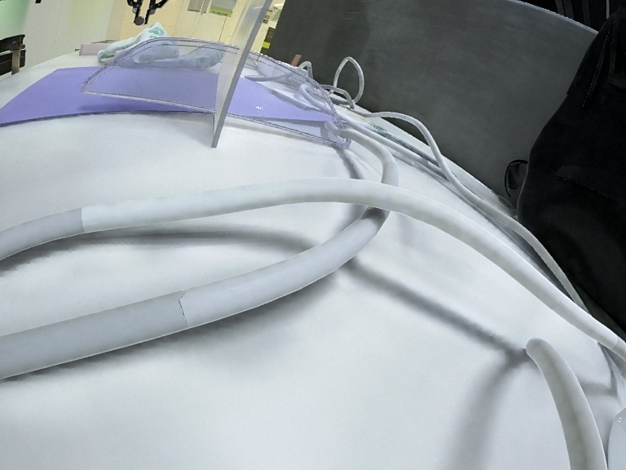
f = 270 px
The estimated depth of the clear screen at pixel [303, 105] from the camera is one hundred seventy-five millimetres.
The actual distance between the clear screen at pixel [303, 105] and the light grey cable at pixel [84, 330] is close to one hundred eighty-one millimetres.
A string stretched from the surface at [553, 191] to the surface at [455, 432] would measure three hundred eight millimetres.
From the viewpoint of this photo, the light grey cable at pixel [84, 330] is thirty-two millimetres away.
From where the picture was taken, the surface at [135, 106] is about one hundred forty-five millimetres away.
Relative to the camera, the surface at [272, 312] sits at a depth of sixty-five millimetres.
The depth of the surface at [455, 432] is fifty millimetres.
